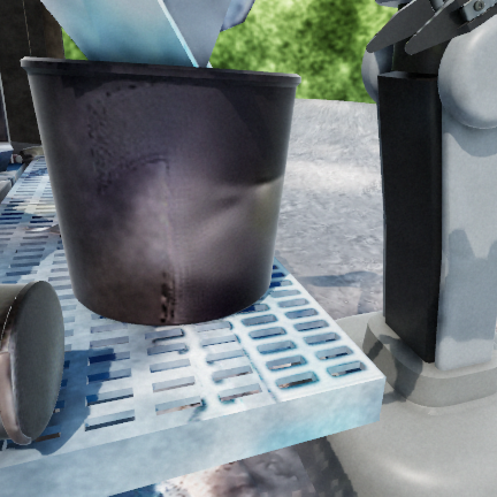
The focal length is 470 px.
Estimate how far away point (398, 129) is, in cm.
75.7
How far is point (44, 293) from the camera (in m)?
0.24
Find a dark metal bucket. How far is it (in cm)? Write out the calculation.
Position in the image: (204, 153)
Edges: (145, 325), (161, 64)
Size in pixels = sqrt((161 - 145)^2 + (325 - 64)^2) = 261 px
Actual size: about 17.8 cm
Distance from the camera = focal length * actual size / size in pixels = 470 * 17.8 / 261 = 32.1 cm
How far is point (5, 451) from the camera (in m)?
0.23
